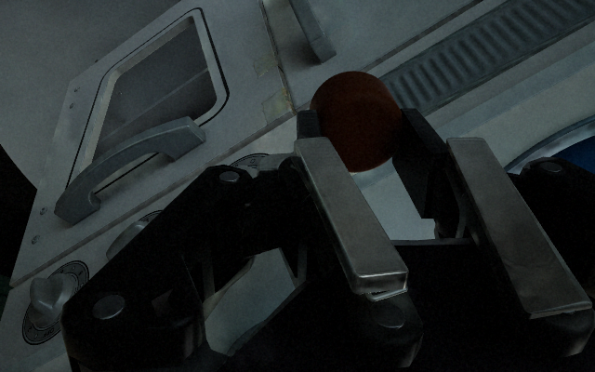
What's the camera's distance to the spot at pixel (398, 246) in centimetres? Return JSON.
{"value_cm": 10.2}
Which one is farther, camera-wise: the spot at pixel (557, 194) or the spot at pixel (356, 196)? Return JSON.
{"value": "spot at pixel (557, 194)"}
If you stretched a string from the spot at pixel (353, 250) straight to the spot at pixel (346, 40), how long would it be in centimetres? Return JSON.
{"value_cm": 26.8}
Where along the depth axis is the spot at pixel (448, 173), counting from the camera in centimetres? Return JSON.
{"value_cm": 12.7}
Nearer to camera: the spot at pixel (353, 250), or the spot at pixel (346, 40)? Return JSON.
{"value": "spot at pixel (353, 250)"}
